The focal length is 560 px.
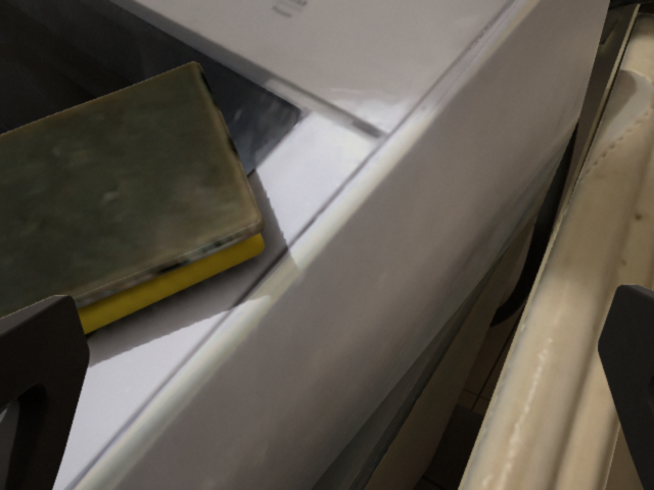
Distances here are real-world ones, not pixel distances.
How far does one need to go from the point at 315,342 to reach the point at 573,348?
11.3 cm

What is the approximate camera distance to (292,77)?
0.736ft

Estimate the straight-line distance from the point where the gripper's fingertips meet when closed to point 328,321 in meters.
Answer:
0.12

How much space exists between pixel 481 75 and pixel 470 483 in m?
0.16

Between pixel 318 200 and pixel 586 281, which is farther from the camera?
pixel 586 281

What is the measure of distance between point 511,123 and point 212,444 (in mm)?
187

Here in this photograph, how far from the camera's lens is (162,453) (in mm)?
178

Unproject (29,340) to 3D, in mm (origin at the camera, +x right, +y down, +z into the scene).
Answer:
(-42, 13, 78)

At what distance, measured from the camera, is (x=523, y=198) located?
0.33 m

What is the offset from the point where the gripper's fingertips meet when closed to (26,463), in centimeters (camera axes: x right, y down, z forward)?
(-4.5, 1.8, -1.5)

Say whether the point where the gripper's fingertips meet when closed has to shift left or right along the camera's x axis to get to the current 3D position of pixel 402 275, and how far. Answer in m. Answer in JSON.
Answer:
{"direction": "right", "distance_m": 0.030}

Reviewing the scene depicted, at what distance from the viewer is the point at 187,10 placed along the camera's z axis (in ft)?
0.83

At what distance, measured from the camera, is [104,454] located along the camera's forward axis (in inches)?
6.45

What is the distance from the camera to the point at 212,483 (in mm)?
200

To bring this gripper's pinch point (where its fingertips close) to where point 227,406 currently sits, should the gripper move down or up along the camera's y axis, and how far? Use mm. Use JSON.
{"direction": "down", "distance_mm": 43}

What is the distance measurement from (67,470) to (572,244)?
231 millimetres

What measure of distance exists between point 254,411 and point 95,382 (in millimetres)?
57

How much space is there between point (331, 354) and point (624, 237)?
0.16 metres

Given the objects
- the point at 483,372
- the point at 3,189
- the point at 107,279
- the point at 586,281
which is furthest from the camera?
the point at 483,372

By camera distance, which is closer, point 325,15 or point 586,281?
point 325,15

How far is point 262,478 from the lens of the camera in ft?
0.73

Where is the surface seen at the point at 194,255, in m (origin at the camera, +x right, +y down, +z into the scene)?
(-0.039, 0.003, 0.165)

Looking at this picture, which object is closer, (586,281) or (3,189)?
(3,189)

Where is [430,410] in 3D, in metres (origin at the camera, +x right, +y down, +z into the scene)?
(0.106, 0.169, 0.565)

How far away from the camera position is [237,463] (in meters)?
0.21

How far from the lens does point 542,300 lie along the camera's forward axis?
25.3 cm

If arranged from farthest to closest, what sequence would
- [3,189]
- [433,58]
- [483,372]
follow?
[483,372] → [433,58] → [3,189]
